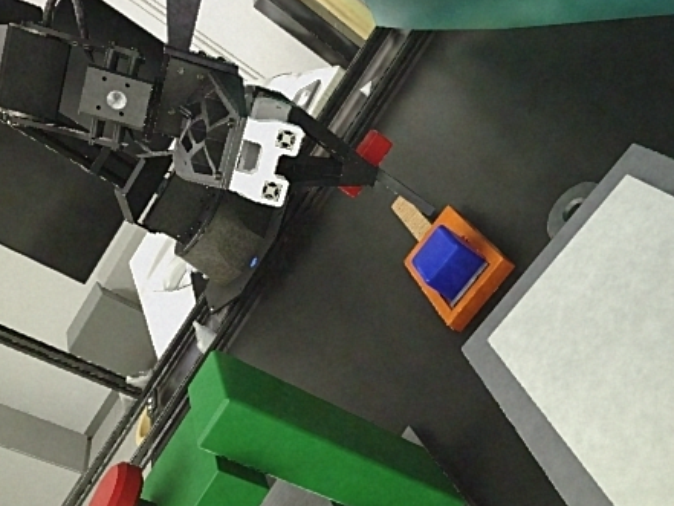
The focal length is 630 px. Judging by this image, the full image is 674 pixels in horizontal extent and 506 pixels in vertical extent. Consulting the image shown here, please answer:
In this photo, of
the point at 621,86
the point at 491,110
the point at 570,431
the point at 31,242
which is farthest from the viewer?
the point at 31,242

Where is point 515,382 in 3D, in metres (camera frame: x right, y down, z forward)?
(0.079, 0.058, 0.274)

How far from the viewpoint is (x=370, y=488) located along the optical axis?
33.3 centimetres

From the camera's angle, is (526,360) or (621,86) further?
(621,86)

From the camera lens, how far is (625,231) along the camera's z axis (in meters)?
0.26

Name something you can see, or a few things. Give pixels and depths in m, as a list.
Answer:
- red handle (372,147): 0.425 m
- blue block (447,266): 0.449 m

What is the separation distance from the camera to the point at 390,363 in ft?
1.68

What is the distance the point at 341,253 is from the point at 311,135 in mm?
325

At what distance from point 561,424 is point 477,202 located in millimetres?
308

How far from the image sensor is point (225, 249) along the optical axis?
81.0 centimetres

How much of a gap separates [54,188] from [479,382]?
1.38 metres

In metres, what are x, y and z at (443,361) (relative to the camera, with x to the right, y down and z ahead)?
(0.079, 0.080, 0.456)

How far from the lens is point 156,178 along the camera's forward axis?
2.623 ft

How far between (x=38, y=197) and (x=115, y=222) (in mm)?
178

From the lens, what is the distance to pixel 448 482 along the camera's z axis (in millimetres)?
371

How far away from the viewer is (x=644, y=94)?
0.42 metres

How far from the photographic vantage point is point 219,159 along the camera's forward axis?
14.04 inches

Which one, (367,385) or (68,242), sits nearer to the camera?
(367,385)
